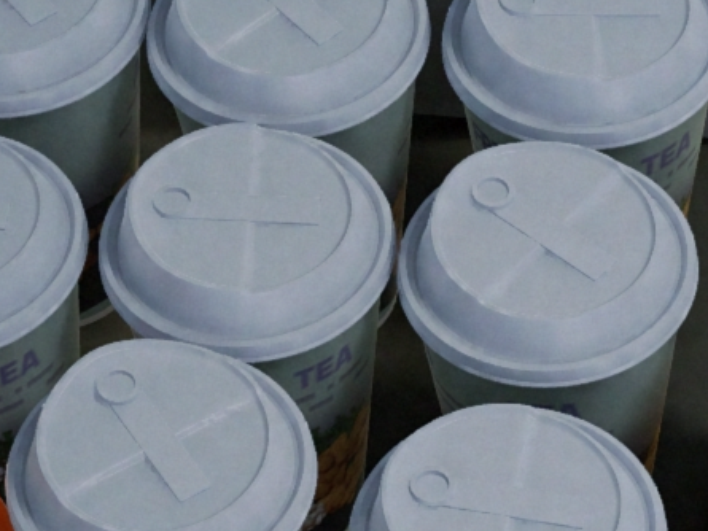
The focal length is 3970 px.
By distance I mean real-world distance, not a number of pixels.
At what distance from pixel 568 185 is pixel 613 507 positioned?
0.124m

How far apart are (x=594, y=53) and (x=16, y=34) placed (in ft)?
0.618

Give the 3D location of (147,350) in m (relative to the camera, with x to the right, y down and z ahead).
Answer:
(-0.062, 0.026, 1.193)

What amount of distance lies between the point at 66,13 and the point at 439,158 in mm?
196

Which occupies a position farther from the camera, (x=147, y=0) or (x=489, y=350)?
(x=147, y=0)

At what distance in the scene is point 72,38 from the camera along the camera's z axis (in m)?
1.291

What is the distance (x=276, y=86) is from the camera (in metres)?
1.272

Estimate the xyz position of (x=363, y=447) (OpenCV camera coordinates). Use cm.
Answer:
(0.3, 6.0, 130.5)

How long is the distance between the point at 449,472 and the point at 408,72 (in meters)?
0.181

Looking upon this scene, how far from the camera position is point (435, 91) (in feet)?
4.664

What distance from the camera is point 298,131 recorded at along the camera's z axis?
1.274 m

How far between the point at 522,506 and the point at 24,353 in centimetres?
18.4

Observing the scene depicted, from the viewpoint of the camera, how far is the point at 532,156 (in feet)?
4.057

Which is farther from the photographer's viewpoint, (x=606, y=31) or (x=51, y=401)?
(x=606, y=31)

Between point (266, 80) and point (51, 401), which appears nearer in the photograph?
point (51, 401)

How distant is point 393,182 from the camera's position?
133.1 cm

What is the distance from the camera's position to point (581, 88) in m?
1.259

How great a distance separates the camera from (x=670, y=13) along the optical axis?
128.0 cm

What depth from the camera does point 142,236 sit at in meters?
1.222

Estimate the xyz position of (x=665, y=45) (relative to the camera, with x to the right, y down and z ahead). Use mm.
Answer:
(100, -71, 1271)

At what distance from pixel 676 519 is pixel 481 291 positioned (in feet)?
0.528
